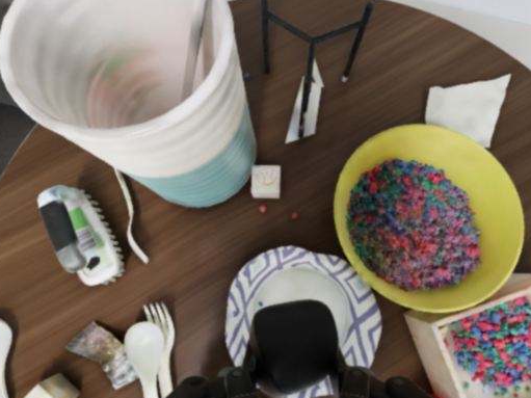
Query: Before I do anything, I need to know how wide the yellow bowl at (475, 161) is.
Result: Probably around 17.7 cm.
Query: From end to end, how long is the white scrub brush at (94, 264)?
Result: Looks like 10.5 cm.
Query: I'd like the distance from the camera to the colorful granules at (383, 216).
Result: Close to 32.4 cm.
